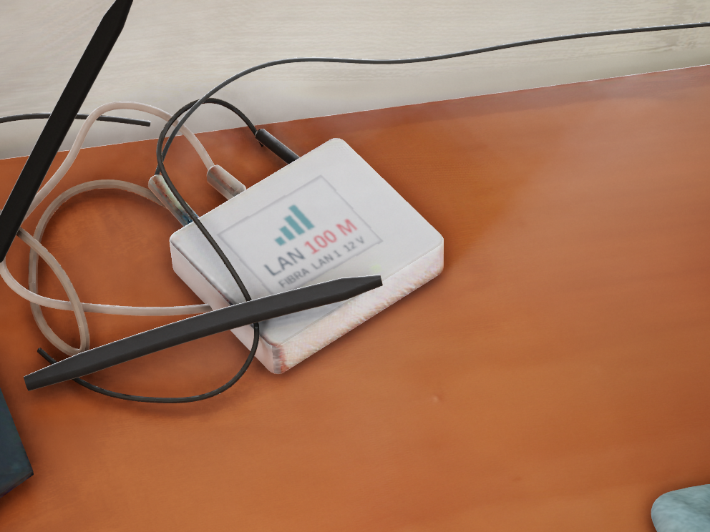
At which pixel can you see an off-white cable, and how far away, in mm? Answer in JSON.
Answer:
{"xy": [41, 319], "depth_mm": 1470}

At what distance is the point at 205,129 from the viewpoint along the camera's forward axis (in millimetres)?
1586

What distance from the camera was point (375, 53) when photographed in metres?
1.553

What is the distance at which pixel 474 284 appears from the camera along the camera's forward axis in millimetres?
1496

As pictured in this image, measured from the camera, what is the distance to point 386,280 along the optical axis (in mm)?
1464

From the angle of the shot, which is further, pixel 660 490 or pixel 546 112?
pixel 546 112

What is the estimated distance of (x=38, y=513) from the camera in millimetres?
1410

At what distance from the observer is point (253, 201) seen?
4.893ft

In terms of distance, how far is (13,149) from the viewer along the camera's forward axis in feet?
5.151

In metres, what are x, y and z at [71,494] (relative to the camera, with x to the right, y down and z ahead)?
(-0.144, 0.116, 1.416)

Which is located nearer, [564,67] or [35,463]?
[35,463]

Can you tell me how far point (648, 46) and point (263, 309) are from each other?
29.8 cm

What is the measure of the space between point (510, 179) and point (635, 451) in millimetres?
186

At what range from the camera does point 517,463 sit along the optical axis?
1.430 meters

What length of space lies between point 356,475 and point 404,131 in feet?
0.741

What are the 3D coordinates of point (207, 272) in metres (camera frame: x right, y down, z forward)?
(-0.077, 0.003, 1.464)

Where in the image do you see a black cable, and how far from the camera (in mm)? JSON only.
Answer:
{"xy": [233, 272], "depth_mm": 1451}

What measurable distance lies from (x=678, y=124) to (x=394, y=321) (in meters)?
0.209

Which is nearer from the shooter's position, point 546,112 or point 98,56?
point 98,56
